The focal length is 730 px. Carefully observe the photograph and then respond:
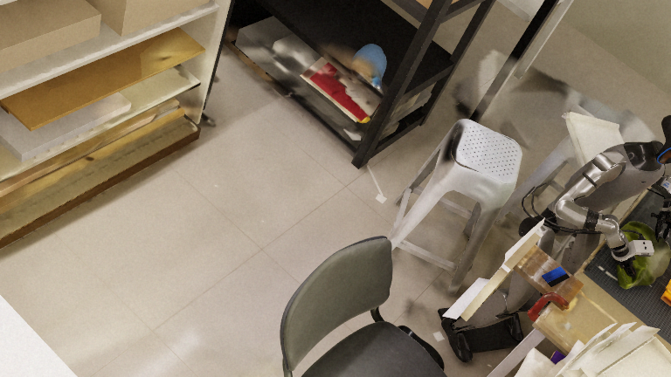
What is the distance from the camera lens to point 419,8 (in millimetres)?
2910

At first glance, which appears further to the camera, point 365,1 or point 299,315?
point 365,1

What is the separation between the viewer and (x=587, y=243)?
2664mm

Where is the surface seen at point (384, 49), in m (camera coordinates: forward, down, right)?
(3.451, -0.662, 0.235)

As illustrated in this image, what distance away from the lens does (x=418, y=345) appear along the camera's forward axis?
233.2 centimetres

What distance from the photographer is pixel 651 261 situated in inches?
96.80

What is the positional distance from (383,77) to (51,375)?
2.123 metres

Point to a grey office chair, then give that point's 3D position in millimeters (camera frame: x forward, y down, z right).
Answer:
(349, 287), at (2196, 300, 41)

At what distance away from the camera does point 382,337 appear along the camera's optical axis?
2316mm

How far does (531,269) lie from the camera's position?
2.247 metres

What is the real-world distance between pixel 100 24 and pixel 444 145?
1367mm

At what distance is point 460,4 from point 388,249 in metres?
1.298

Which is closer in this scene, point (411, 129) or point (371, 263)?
point (371, 263)

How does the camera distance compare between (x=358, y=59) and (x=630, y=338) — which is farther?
(x=358, y=59)

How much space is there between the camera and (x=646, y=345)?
193.1 cm

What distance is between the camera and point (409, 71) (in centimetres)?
304.9

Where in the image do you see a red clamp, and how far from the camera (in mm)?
(533,311), 2234 mm

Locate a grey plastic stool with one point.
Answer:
(488, 170)

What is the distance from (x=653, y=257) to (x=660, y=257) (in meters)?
0.037

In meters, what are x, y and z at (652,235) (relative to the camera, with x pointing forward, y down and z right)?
(2.549, 0.164, 1.111)
